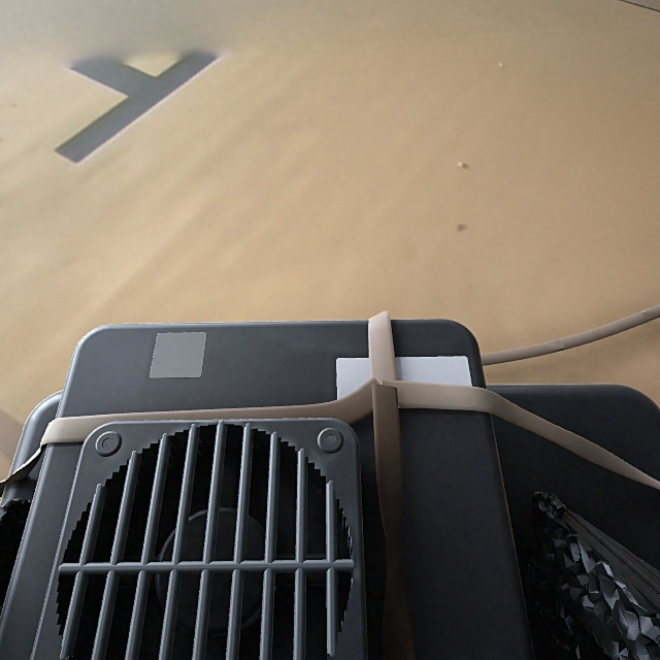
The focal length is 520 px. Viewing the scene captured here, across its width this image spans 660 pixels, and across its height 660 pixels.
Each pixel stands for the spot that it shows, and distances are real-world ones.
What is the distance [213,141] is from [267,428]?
0.582 ft

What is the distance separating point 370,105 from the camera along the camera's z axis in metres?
0.230

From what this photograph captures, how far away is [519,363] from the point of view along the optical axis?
0.164 metres

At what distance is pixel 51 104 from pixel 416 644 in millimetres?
258

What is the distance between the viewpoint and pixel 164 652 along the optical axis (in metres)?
0.061

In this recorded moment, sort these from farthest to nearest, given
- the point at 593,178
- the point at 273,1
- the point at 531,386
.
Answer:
the point at 273,1 > the point at 593,178 > the point at 531,386

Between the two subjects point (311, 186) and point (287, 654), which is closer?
point (287, 654)

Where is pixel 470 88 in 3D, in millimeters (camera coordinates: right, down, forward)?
(64, -110, 234)

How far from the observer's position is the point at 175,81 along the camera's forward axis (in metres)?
0.242

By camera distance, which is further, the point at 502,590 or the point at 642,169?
the point at 642,169

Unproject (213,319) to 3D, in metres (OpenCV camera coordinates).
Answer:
(-0.039, -0.004, 0.174)

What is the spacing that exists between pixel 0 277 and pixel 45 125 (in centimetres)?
8.3

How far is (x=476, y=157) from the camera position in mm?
211

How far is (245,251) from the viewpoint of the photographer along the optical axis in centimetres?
18.9

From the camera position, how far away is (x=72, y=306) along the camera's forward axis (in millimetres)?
177

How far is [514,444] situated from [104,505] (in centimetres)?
8.7

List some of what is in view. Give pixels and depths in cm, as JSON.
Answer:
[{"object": "thin grey-brown cord", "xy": [552, 349], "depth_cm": 15.9}]

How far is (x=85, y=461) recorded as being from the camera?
0.073 meters
